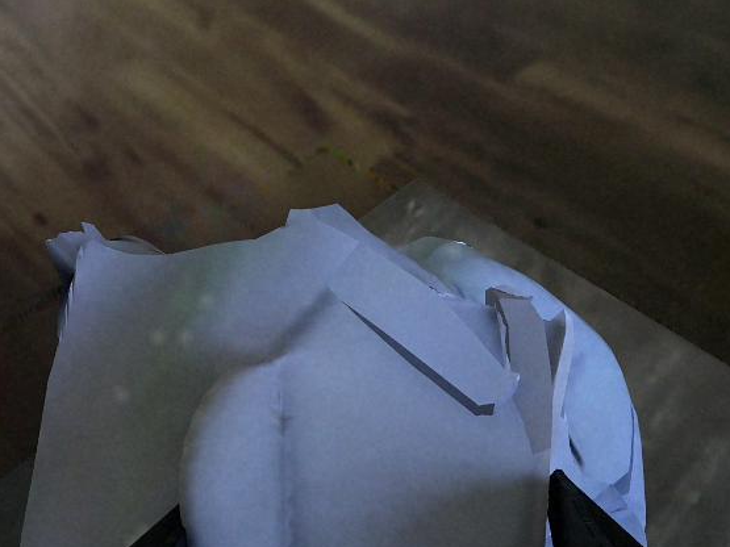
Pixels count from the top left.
Q: Say the depth of the spot at pixel (478, 226). Measure in cm. Reply in plain English.
A: Depth: 56.0cm.
Q: Depth to the spot at pixel (292, 275), please. Measure in cm. Reply in plain English.
A: About 12.2cm from the camera.
Q: Please compute the straight-line distance between the spot at pixel (382, 251) and the spot at pixel (549, 395). Measure in cm. Reply in plain English.
A: Best guess: 3.8cm.
Q: The spot at pixel (308, 247) — depth (cm)? Reply in plain English.
A: The camera is 12.4cm from the spot at pixel (308, 247).
Q: Which of the spot at pixel (145, 512) or the spot at pixel (274, 489) is the shorter distance from the camera? Reply in plain English.
A: Pretty sure it's the spot at pixel (274, 489).
Q: I'd like to know the distance between the spot at pixel (145, 512) and the spot at pixel (292, 275). Measure in cm. Reply in plain English.
A: ~4.5cm
Q: Check whether the spot at pixel (382, 251) lies at a greater depth than the spot at pixel (549, 395).
A: Yes.
